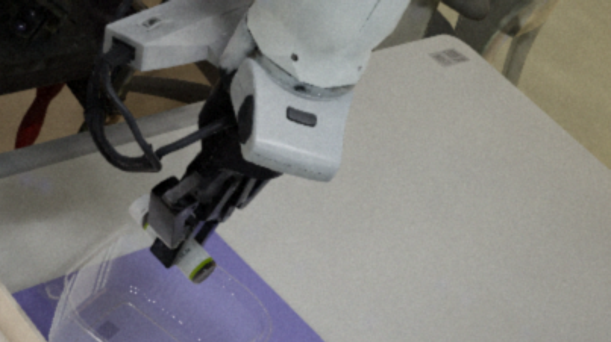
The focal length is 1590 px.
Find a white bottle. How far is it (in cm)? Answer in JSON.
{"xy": [202, 261], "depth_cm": 119.3}
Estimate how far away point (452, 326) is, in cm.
156.4
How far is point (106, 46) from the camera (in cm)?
107.4
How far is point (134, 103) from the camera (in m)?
3.057
